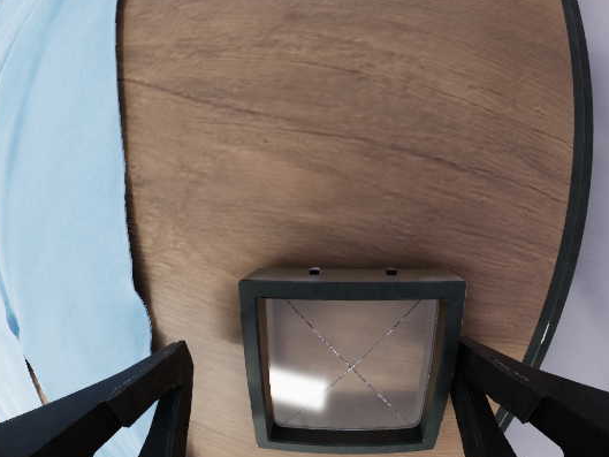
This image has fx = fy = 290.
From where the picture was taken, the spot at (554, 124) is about 3.4 inches away.
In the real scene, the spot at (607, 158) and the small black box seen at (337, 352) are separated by 7.9 inches, point to point.
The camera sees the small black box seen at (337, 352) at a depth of 3.6 inches.
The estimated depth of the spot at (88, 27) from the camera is 4.1 inches.
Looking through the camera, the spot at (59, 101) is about 4.4 inches away.
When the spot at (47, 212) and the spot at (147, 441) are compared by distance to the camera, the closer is the spot at (147, 441).
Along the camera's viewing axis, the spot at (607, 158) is 4.2 inches out.
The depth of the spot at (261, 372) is 3.4 inches.
